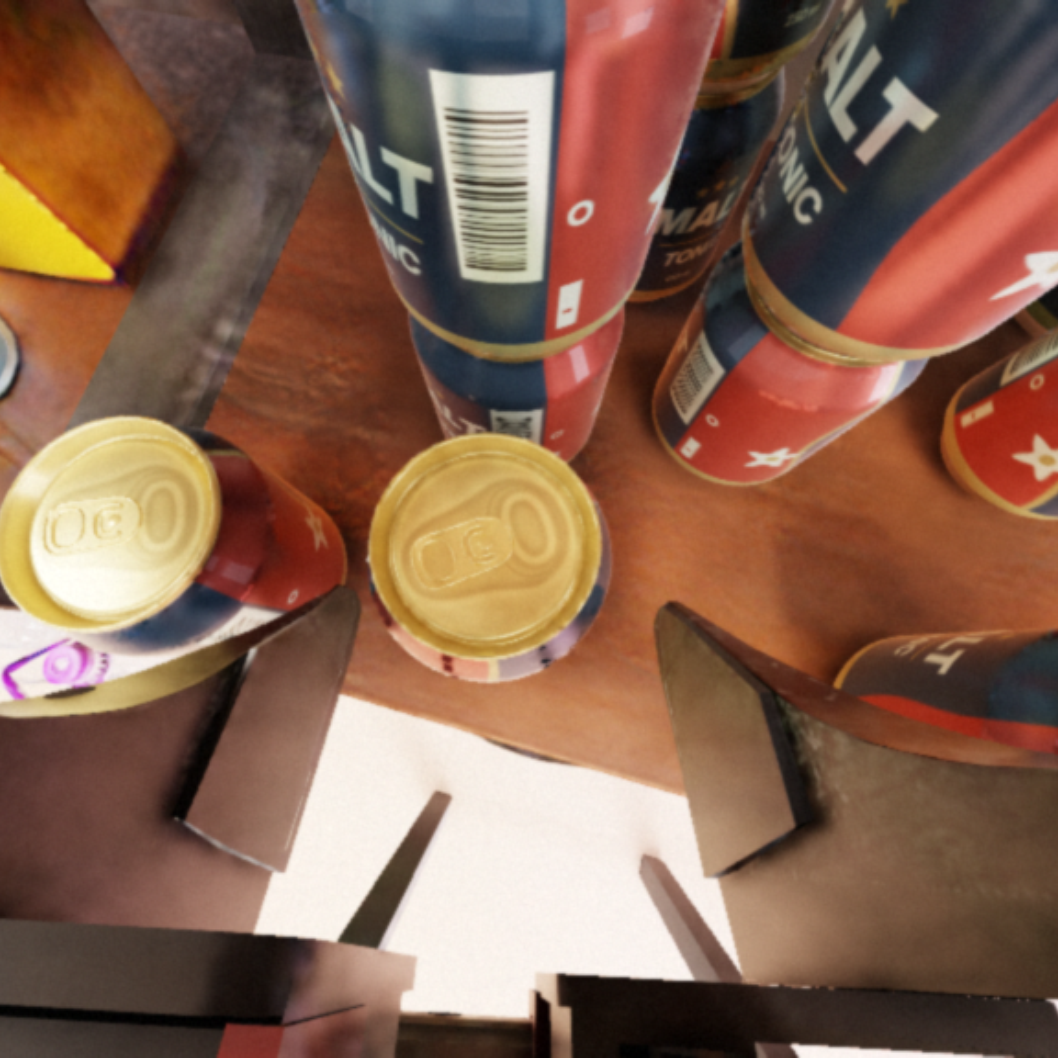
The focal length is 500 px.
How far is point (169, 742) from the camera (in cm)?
7.4
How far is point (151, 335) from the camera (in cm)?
23.7
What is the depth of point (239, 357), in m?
0.24
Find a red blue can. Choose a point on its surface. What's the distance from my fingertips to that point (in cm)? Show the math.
Where the fingertips would meet: at (504, 592), depth ~ 14.1 cm
Red blue can: at (491, 574), depth ~ 11.8 cm
Forward = object depth - fingertip depth = 11.8 - 14.1 = -2.3 cm
Right of the fingertips ~ -0.3 cm
Down from the fingertips ~ -0.7 cm
Total distance = sqrt(forward**2 + right**2 + down**2) = sqrt((-2.3)**2 + (-0.3)**2 + (-0.7)**2) = 2.4 cm
